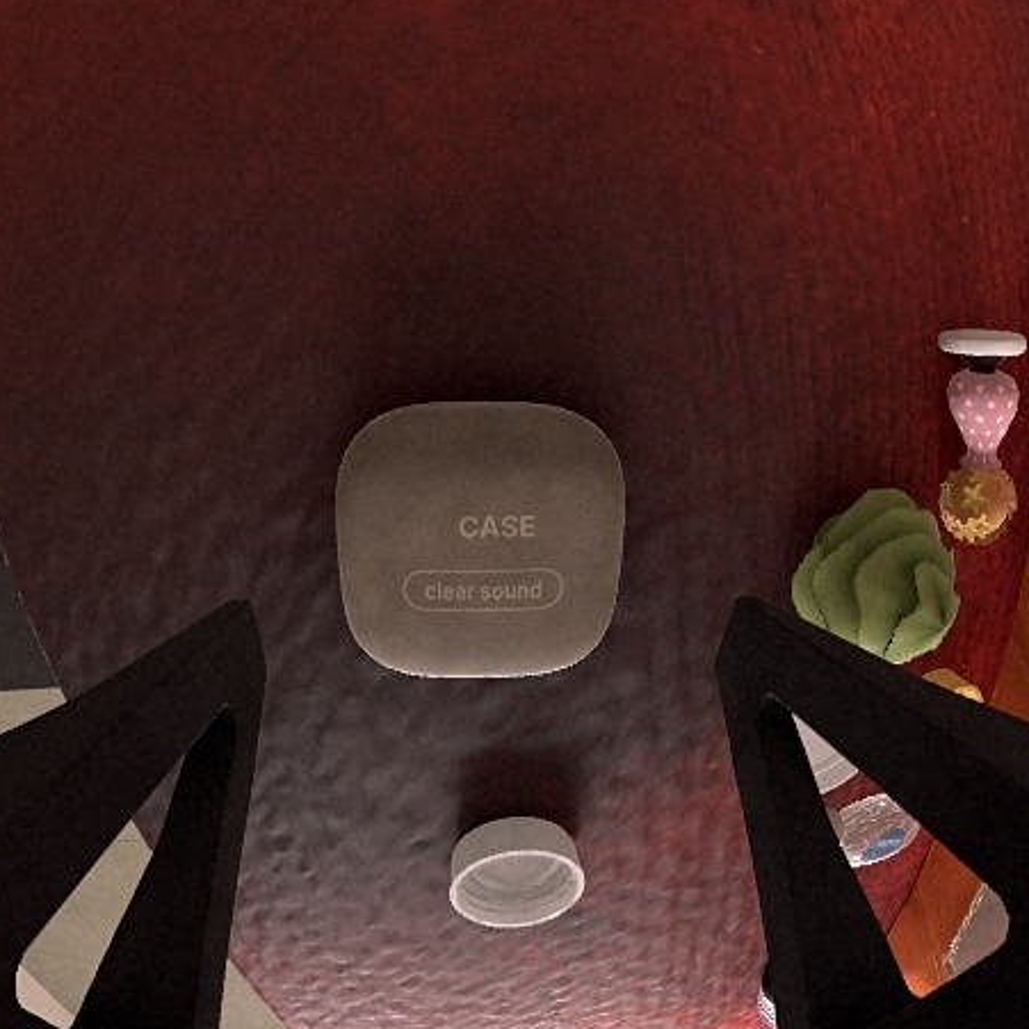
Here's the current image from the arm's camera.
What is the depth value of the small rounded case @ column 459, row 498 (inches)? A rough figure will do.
That's 4 inches.
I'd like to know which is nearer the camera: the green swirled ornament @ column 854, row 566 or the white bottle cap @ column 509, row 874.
The green swirled ornament is closer to the camera.
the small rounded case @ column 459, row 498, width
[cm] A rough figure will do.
Close to 5 centimetres.
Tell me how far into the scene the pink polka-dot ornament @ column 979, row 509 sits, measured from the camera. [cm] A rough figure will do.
Roughly 10 centimetres.
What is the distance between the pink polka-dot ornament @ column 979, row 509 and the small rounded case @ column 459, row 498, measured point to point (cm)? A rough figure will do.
They're about 12 centimetres apart.
